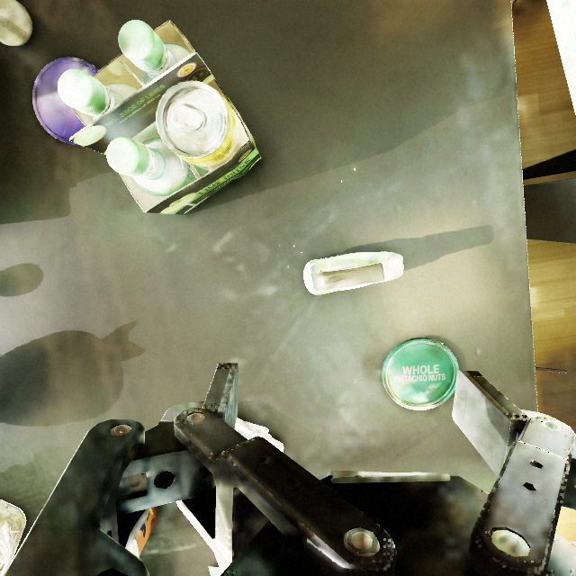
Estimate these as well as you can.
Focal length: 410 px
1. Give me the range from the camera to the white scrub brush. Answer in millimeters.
About 392mm from the camera.
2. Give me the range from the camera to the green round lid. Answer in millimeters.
About 471mm from the camera.
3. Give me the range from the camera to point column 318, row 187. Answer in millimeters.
About 444mm from the camera.
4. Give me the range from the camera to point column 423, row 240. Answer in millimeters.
About 449mm from the camera.
